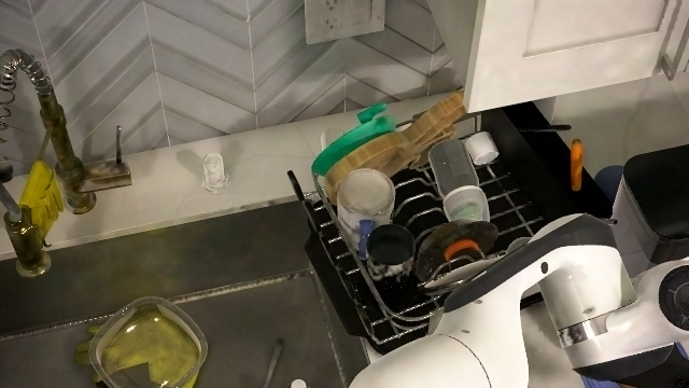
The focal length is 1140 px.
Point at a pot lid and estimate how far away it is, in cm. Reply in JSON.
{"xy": [453, 282], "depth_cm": 153.7}
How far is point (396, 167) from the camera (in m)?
1.713
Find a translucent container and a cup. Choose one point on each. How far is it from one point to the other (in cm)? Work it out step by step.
Translucent container: at (460, 205), depth ≈ 166.3 cm
Cup: at (390, 257), depth ≈ 164.8 cm
Offset across the image ≈ 12.6 cm
Depth offset = 166.3 − 164.8 = 1.5 cm
Straight-line distance = √(offset across the image² + depth offset²) = √(12.6² + 1.5²) = 12.7 cm
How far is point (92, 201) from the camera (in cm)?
178.7
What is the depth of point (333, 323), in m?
1.914
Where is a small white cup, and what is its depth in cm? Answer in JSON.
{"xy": [479, 148], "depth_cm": 175.3}
